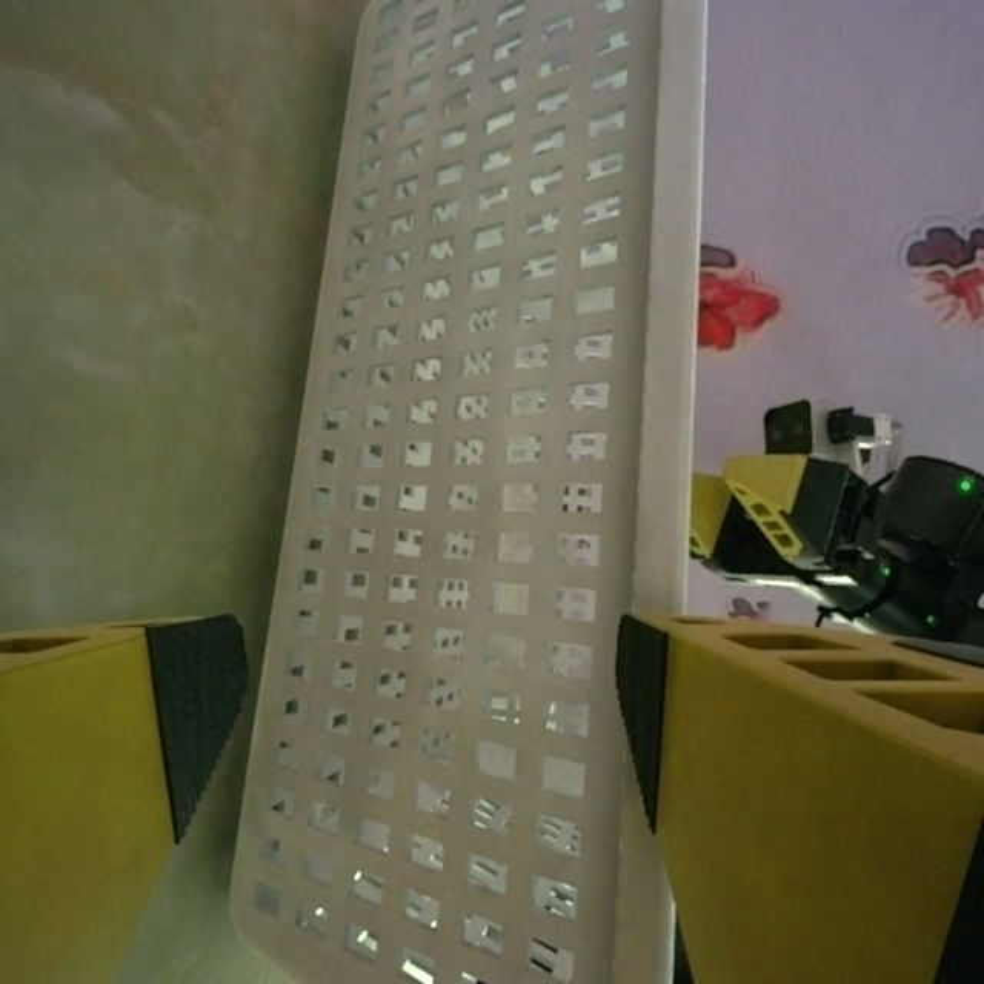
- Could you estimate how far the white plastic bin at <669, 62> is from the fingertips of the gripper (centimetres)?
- I estimate 11.5 cm.
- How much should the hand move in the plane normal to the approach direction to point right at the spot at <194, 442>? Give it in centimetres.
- It's 6.0 cm to the left and 2.2 cm up.
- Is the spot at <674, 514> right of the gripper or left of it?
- Right, no doubt.
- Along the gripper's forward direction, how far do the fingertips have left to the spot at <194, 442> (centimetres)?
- Around 5.3 cm forward.
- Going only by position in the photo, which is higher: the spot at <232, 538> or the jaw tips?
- In the photo, the spot at <232, 538> appears higher than the jaw tips.
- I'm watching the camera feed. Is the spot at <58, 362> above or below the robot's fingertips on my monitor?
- In the camera image, the spot at <58, 362> is above the robot's fingertips.
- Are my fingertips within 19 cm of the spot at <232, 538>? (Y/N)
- Y
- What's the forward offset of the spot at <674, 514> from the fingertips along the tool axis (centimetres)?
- Approximately 1.0 cm.
